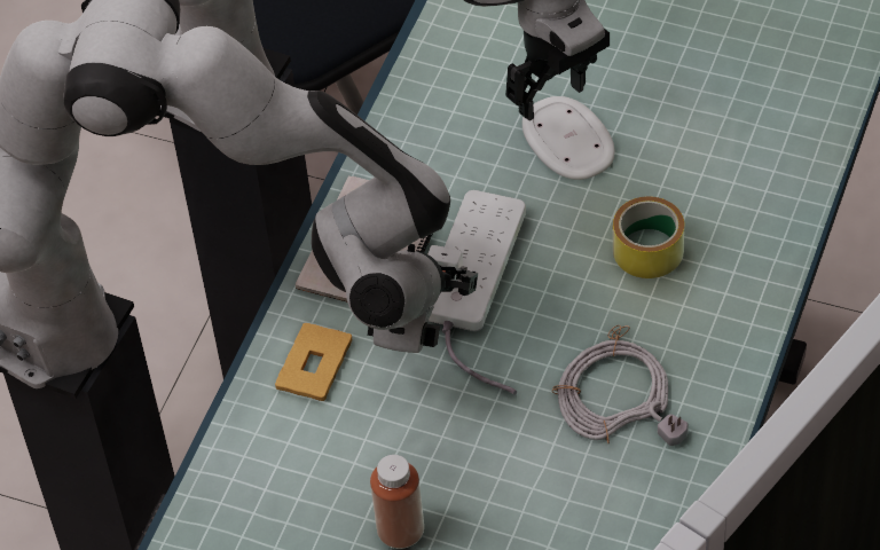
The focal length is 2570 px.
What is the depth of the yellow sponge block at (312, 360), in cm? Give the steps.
Actual size ≈ 7.6 cm
Edge pixels: (289, 350), (337, 372)
Apparent size = √((337 − 289)² + (372 − 350)²) = 53 px
Distance from the camera = focal length × actual size / apparent size = 2570 × 7.6 / 53 = 368.5 cm
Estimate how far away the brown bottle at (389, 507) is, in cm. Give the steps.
Actual size ≈ 6.2 cm
Edge pixels: (373, 510), (421, 503)
Apparent size = √((421 − 373)² + (510 − 503)²) = 49 px
Distance from the camera = focal length × actual size / apparent size = 2570 × 6.2 / 49 = 325.2 cm
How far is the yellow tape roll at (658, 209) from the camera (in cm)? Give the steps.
Actual size ≈ 11.6 cm
Edge pixels: (648, 196), (648, 278)
Apparent size = 278 − 196 = 82 px
Distance from the camera = focal length × actual size / apparent size = 2570 × 11.6 / 82 = 363.6 cm
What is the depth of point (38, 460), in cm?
375.3
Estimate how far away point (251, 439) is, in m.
3.464
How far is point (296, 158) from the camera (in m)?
4.001
